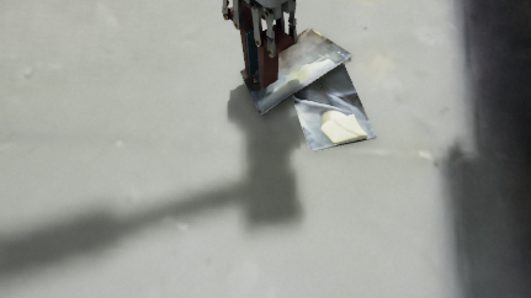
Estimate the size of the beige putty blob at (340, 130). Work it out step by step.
True size ≈ 3.9 cm
Endpoints: (324, 134), (359, 126)
Apparent size = √((359 − 324)² + (134 − 126)²) = 36 px
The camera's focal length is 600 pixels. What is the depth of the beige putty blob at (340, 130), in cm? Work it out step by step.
Depth = focal length × true size ÷ apparent size = 600 × 3.9 ÷ 36 = 65.0 cm
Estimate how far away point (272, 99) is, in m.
0.66
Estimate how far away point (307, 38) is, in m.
0.72
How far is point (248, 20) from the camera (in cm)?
59.9
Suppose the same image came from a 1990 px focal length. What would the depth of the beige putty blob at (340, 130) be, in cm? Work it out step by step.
Depth = focal length × true size ÷ apparent size = 1990 × 3.9 ÷ 36 = 215.6 cm
